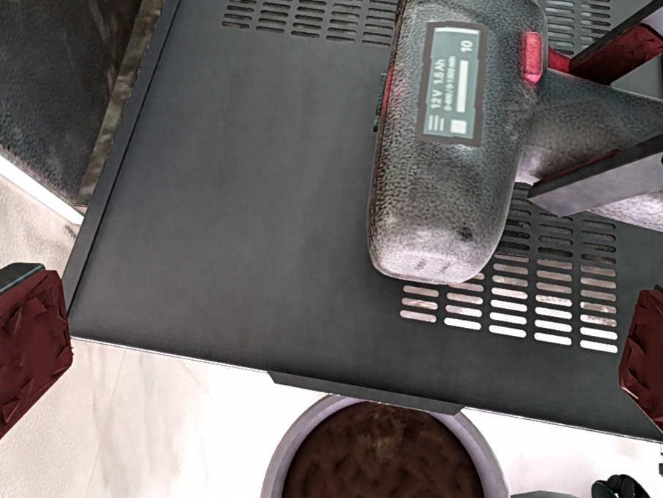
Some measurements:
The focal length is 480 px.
Camera-to-dark grey side panel at (260, 255) range? Use cm.
27.4
Need to know the nearer one: the point at (268, 9) or the point at (632, 142).
point at (632, 142)
What's the depth of the point at (651, 163) in this frame? Use cm.
14.5
So which is further, the point at (662, 350) or the point at (540, 396)?
point at (540, 396)
Is the point at (306, 318) less than 50 cm out from the lens?
yes
Would you say the point at (113, 42) sits under 80 cm away from the camera?
yes
